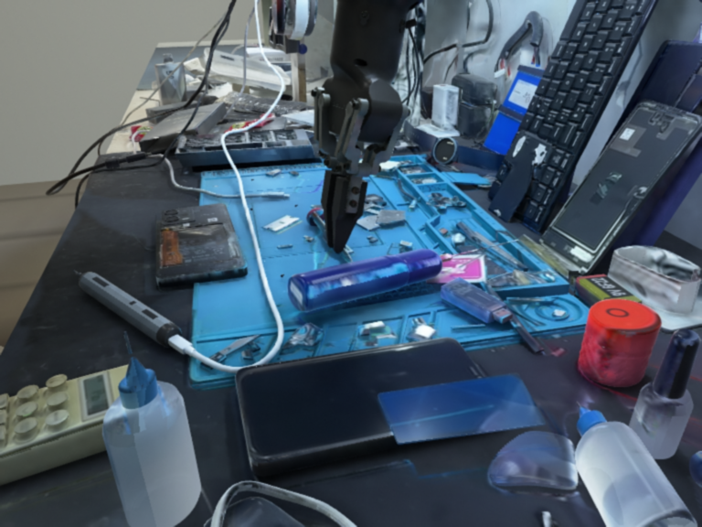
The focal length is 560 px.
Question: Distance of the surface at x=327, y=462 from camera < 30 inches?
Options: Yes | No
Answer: Yes

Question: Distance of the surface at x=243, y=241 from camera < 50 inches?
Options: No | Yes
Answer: Yes

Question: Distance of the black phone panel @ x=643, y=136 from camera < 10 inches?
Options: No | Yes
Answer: No

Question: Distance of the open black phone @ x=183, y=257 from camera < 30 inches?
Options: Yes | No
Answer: Yes

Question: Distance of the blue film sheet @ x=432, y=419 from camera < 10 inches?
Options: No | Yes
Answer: No

